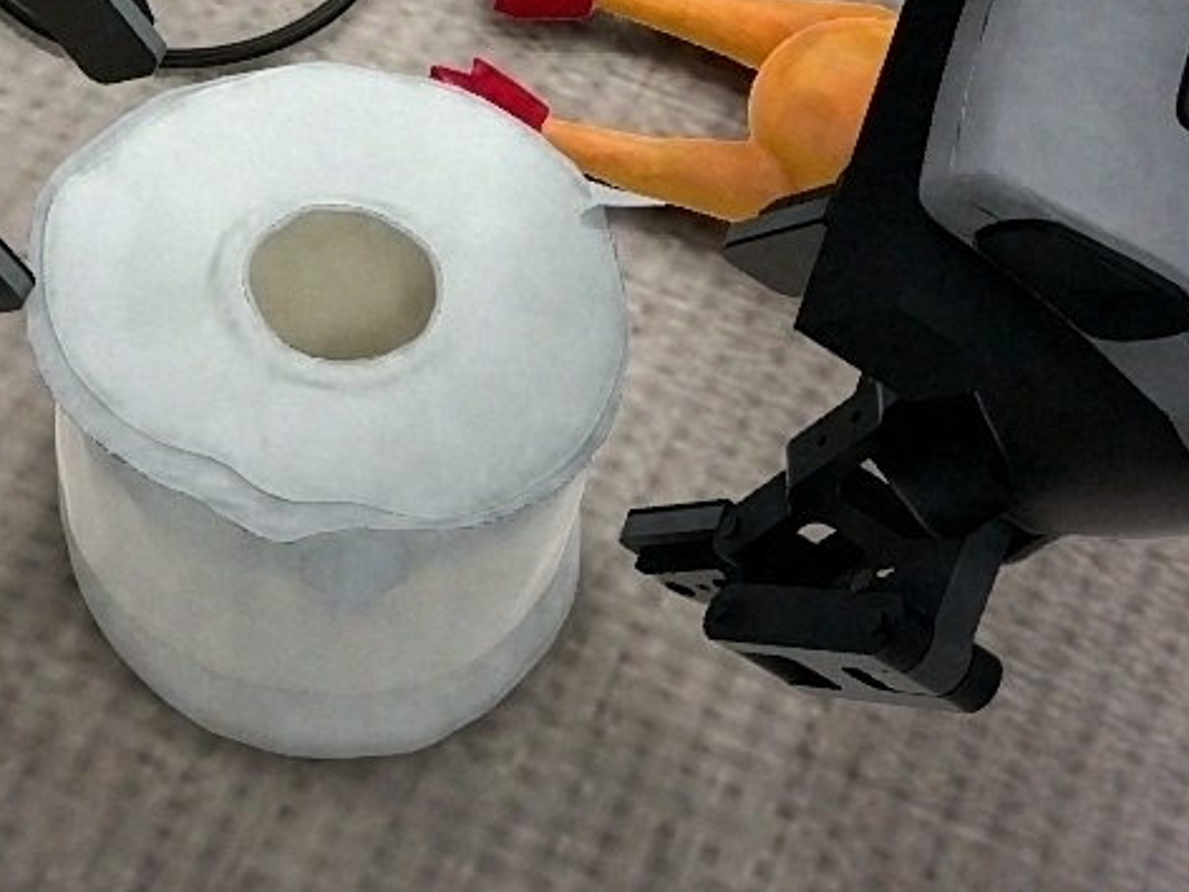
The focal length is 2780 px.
check: width of the white paper towel roll < 60 millimeters? Yes or no?
Answer: No
Please tell me the depth of the white paper towel roll as seen from the camera. Answer in mm.
Answer: 601
